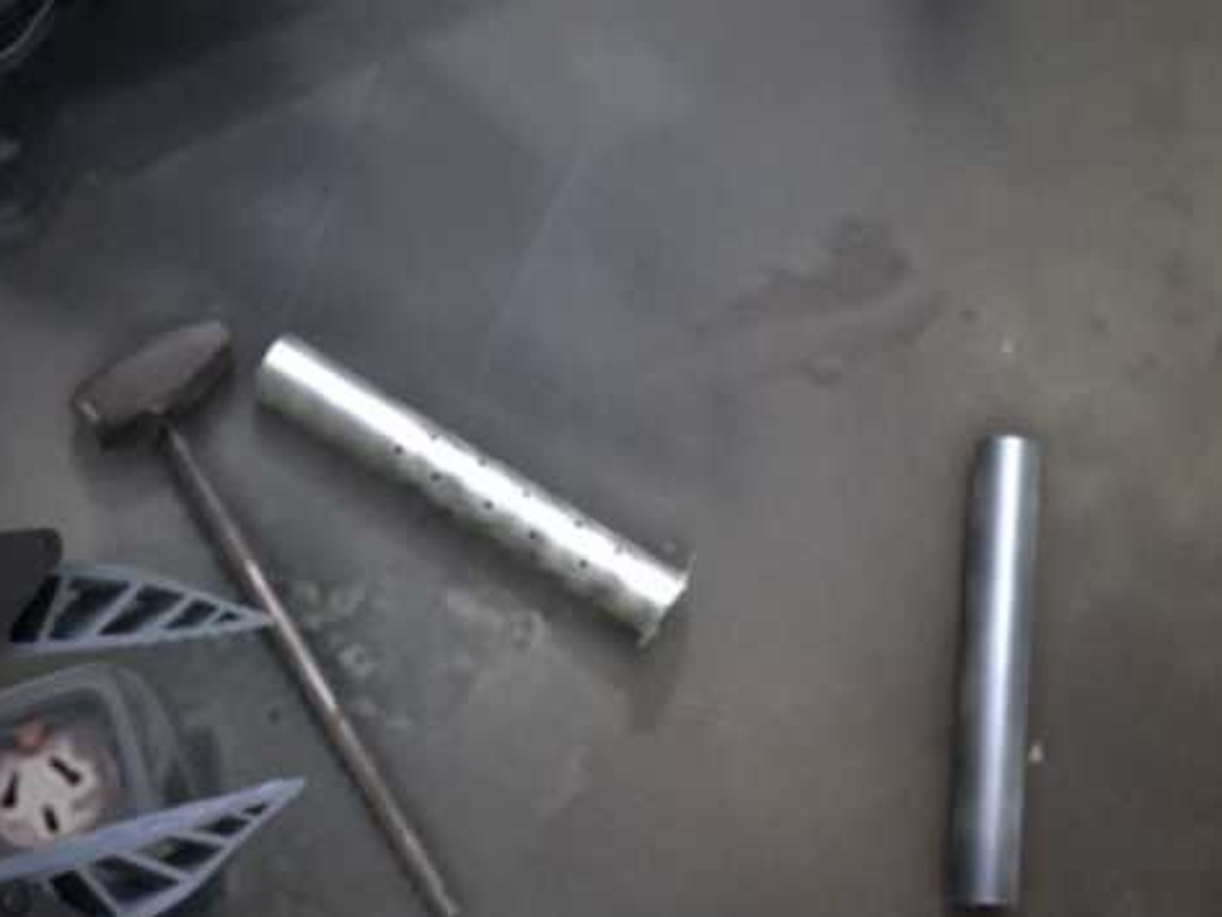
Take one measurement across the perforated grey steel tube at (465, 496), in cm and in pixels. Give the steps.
True span ≈ 15.1 cm
Edges: (253, 379), (672, 610)
Span in the image = sqrt((672 - 253)^2 + (610 - 379)^2) = 478 px
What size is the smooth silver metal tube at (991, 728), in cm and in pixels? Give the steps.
True span ≈ 15.7 cm
Edges: (982, 903), (1007, 435)
Span in the image = sqrt((1007 - 982)^2 + (903 - 435)^2) = 469 px
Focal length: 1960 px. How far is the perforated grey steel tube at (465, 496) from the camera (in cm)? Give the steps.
Depth = focal length * true span / span in the image = 1960 * 15.1 / 478 = 61.9 cm
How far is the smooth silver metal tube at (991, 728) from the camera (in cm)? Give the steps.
Depth = focal length * true span / span in the image = 1960 * 15.7 / 469 = 65.6 cm
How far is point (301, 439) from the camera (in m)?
0.639
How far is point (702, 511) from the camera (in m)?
0.662
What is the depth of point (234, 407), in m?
0.636
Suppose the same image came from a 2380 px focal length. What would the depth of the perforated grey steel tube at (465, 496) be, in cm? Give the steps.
Depth = focal length * true span / span in the image = 2380 * 15.1 / 478 = 75.2 cm
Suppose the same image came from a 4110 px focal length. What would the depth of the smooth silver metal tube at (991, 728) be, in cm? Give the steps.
Depth = focal length * true span / span in the image = 4110 * 15.7 / 469 = 137.6 cm
